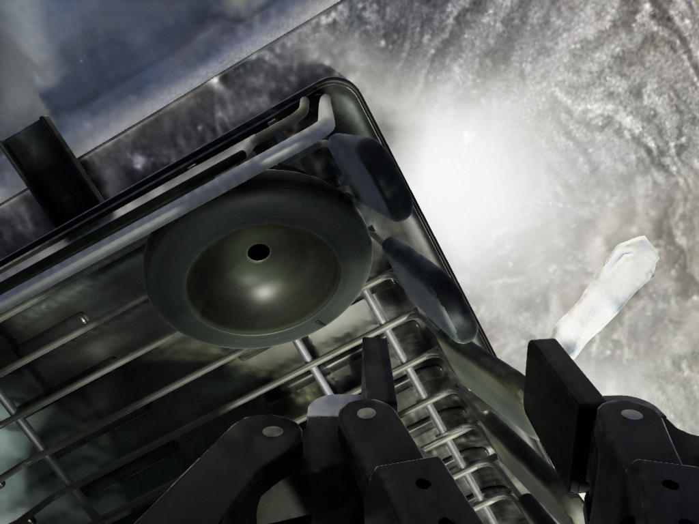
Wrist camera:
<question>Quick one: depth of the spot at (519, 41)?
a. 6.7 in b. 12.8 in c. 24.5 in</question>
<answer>b</answer>
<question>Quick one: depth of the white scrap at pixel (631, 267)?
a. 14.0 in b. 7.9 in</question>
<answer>a</answer>
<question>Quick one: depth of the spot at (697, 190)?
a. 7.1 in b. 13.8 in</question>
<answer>b</answer>
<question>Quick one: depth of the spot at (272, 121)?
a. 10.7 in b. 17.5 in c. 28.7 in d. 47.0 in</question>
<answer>a</answer>
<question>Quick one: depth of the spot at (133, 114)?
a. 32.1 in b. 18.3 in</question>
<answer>b</answer>
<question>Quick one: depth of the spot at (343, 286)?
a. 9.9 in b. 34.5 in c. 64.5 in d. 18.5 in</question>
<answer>a</answer>
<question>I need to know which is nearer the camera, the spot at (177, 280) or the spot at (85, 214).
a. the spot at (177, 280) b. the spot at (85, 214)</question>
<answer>a</answer>
